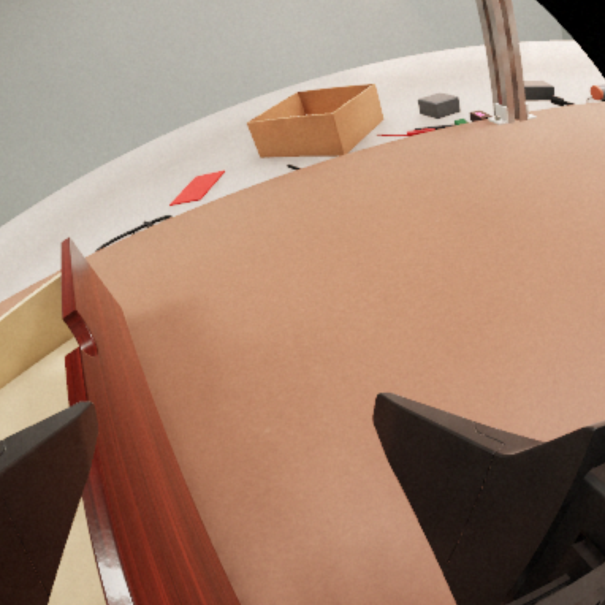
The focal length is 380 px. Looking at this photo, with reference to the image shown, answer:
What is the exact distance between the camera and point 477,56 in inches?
37.62

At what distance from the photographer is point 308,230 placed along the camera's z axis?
399 millimetres

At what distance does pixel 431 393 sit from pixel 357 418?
0.05 meters

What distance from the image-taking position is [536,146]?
1.398ft

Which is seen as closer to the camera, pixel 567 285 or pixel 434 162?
pixel 567 285

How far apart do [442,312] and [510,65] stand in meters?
0.46

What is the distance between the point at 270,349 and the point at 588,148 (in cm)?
50.5

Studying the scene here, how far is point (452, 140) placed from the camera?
485mm

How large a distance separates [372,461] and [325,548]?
0.184ft

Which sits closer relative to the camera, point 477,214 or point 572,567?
point 572,567

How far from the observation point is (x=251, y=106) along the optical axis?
102.0 cm

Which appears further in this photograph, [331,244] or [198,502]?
[331,244]

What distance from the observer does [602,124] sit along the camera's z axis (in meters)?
0.45

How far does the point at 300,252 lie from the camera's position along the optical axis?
14.66 inches

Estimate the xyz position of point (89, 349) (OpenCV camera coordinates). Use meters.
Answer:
(-0.124, 0.026, 0.198)

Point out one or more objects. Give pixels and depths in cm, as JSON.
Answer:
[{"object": "carton", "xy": [303, 124], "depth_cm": 54.6}]

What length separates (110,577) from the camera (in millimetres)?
81

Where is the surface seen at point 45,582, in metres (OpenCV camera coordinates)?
(-0.053, 0.061, 0.053)
